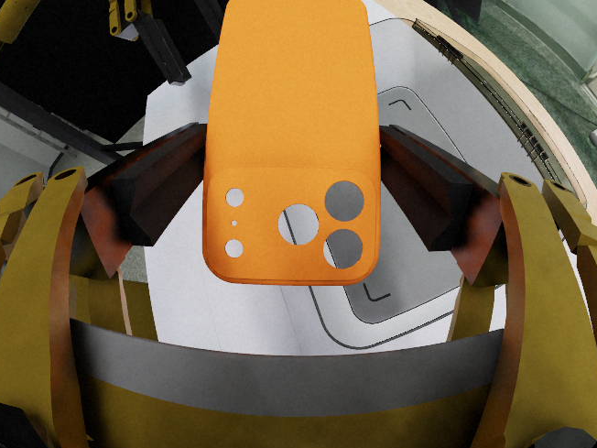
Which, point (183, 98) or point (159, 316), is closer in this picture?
point (159, 316)

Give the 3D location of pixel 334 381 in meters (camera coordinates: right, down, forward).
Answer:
(0.003, 0.012, 0.017)

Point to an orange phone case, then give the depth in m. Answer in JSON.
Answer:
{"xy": [260, 141], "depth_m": 0.101}

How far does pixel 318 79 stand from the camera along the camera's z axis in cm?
10.1

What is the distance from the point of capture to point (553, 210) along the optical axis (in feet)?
0.123

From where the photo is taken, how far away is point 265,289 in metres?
0.259

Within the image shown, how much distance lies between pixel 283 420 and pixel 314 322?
234mm

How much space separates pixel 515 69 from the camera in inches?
30.31

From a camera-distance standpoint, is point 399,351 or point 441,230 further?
point 441,230

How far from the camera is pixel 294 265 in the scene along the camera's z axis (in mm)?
102

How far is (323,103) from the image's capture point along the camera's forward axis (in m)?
0.101

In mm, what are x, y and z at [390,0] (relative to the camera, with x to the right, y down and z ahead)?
(174, -415, 337)

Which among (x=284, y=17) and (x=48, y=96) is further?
(x=48, y=96)

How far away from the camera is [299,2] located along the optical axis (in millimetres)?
99

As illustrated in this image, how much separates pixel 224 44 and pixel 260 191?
75 millimetres

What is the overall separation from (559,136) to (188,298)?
1.677 ft

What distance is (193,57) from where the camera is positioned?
1.135 m

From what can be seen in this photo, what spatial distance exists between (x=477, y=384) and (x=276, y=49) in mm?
128
